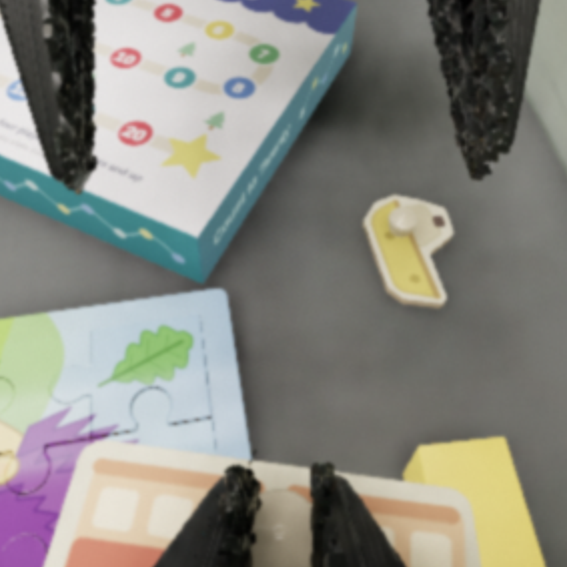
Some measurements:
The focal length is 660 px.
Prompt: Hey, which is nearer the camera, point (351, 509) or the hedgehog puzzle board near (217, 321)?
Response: point (351, 509)

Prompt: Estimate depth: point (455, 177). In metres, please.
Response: 0.307 m

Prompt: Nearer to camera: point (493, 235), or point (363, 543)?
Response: point (363, 543)

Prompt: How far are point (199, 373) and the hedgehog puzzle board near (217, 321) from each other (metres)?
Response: 0.022 m

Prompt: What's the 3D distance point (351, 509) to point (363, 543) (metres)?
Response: 0.008 m

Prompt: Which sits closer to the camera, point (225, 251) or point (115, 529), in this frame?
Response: point (115, 529)

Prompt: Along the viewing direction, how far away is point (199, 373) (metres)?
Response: 0.247 m

